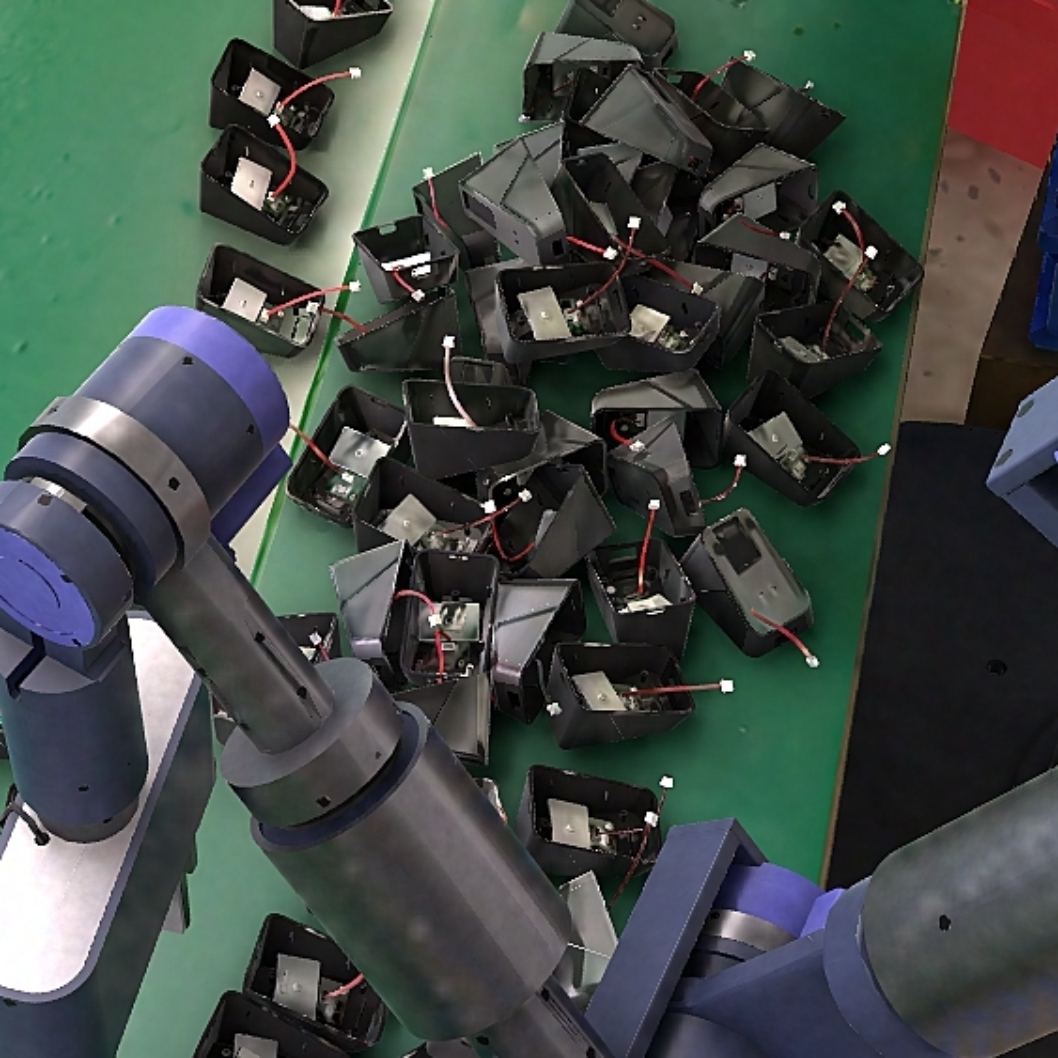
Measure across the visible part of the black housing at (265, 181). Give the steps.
Real span ≈ 6.6 cm
Opposite edges: (212, 146), (315, 214)
Span in the image = √((315 − 212)² + (214 − 146)²) = 123 px
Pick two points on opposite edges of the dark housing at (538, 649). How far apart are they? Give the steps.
Real span ≈ 6.3 cm
Opposite edges: (538, 581), (538, 713)
Span in the image = 713 − 581 = 132 px
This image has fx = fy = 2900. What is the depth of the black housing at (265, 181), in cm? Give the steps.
Distance from the camera = focal length × real span ÷ span in the image = 2900 × 6.6 ÷ 123 = 155.6 cm
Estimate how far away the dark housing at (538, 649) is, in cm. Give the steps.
Distance from the camera = focal length × real span ÷ span in the image = 2900 × 6.3 ÷ 132 = 138.4 cm
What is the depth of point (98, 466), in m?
0.892
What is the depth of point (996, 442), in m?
1.902
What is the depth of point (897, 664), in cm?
179.9
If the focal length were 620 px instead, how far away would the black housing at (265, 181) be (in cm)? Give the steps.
Distance from the camera = focal length × real span ÷ span in the image = 620 × 6.6 ÷ 123 = 33.3 cm
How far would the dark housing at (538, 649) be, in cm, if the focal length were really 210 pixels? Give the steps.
Distance from the camera = focal length × real span ÷ span in the image = 210 × 6.3 ÷ 132 = 10.0 cm
